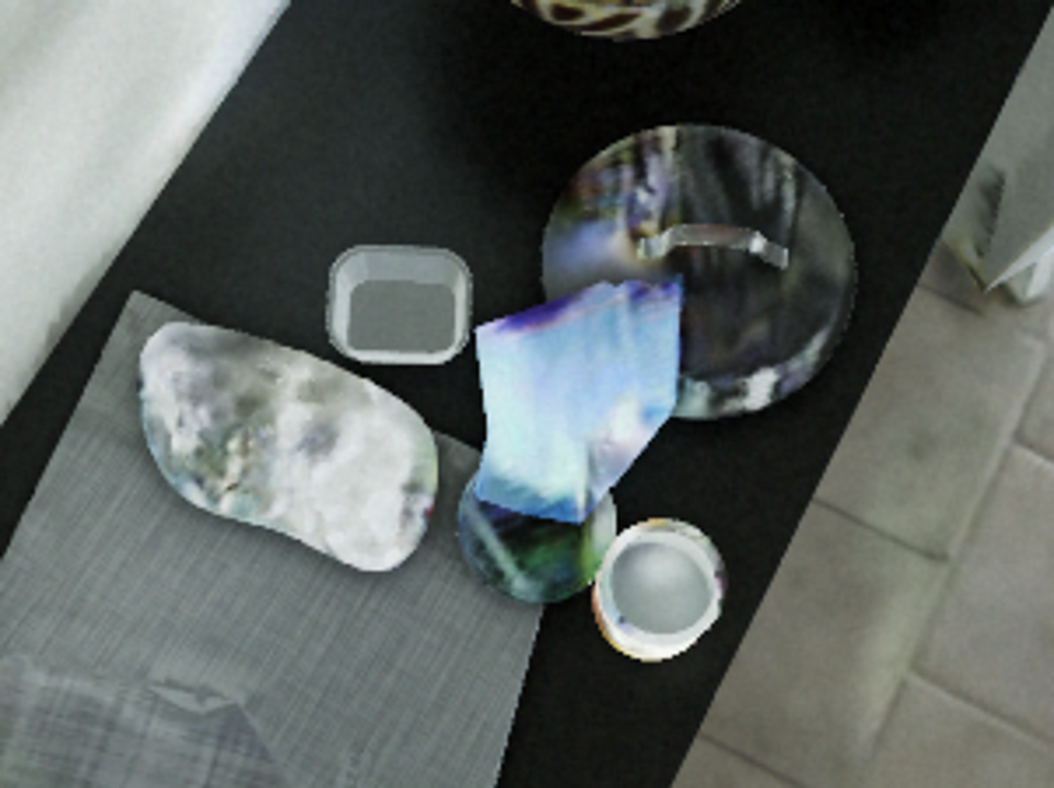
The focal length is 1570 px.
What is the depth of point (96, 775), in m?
0.985
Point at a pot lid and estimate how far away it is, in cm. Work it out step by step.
Pixel: (761, 250)
Endpoints: (595, 157), (818, 367)
Span in the image = √((818 − 595)² + (367 − 157)²) = 306 px
Physical span ≈ 21.5 cm
Distance from the camera = focal length × physical span / span in the image = 1570 × 21.5 / 306 = 110.3 cm
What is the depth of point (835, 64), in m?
1.161
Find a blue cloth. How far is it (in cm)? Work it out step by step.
Pixel: (548, 362)
Endpoints: (577, 291), (577, 521)
Span in the image = 521 − 291 = 230 px
Physical span ≈ 16.0 cm
Distance from the camera = focal length × physical span / span in the image = 1570 × 16.0 / 230 = 109.2 cm
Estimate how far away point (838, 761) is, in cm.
173.7
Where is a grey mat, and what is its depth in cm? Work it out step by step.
Pixel: (211, 635)
Endpoints: (7, 548), (521, 690)
Span in the image = √((521 − 7)² + (690 − 548)²) = 533 px
Physical span ≈ 34.8 cm
Distance from the camera = focal length × physical span / span in the image = 1570 × 34.8 / 533 = 102.5 cm
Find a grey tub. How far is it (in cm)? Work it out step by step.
Pixel: (407, 292)
Endpoints: (329, 304), (468, 304)
Span in the image = 468 − 329 = 139 px
Physical span ≈ 9.4 cm
Distance from the camera = focal length × physical span / span in the image = 1570 × 9.4 / 139 = 106.2 cm
